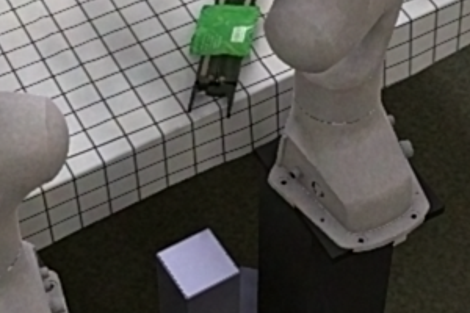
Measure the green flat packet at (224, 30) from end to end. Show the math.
Actual size ≈ 8.3 cm
Endpoints: (196, 30), (253, 30)
Size in the image = 253 - 196 = 57 px
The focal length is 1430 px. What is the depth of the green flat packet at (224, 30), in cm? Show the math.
Distance from the camera = focal length × actual size / size in the image = 1430 × 8.3 / 57 = 208.2 cm
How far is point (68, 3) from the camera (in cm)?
217.1
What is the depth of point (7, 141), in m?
1.510
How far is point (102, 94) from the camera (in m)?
2.047
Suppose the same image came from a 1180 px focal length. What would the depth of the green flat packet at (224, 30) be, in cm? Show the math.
Distance from the camera = focal length × actual size / size in the image = 1180 × 8.3 / 57 = 171.8 cm
